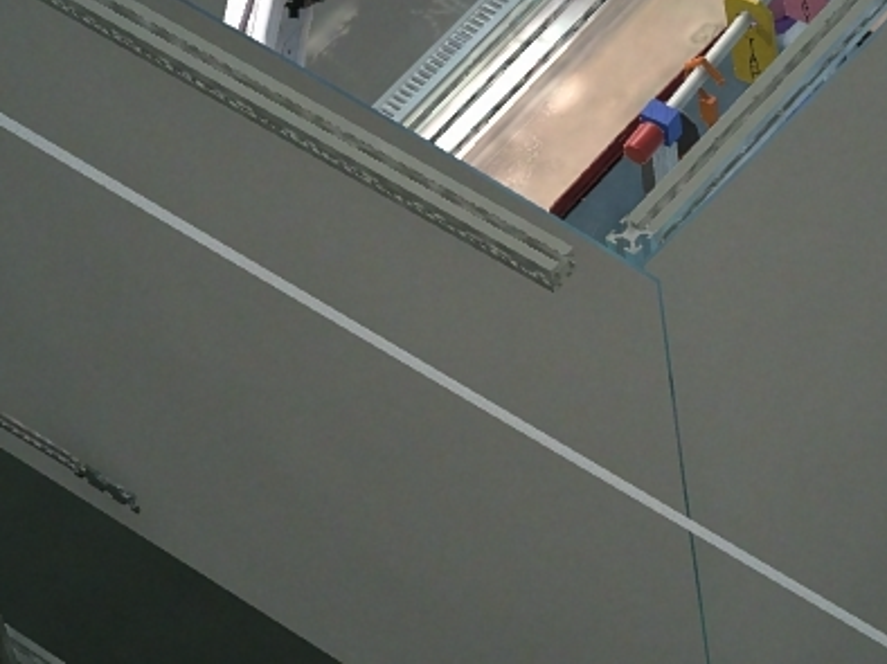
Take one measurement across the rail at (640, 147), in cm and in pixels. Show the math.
Physical size ≈ 4.3 cm
Endpoints: (630, 160), (658, 126)
Size in the image = √((658 − 630)² + (160 − 126)²) = 44 px
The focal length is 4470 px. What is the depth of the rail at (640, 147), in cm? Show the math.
Distance from the camera = focal length × physical size ÷ size in the image = 4470 × 4.3 ÷ 44 = 436.8 cm
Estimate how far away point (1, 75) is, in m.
4.098
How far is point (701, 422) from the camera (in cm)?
374.8
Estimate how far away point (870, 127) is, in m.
3.731
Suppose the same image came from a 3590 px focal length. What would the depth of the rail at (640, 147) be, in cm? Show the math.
Distance from the camera = focal length × physical size ÷ size in the image = 3590 × 4.3 ÷ 44 = 350.8 cm
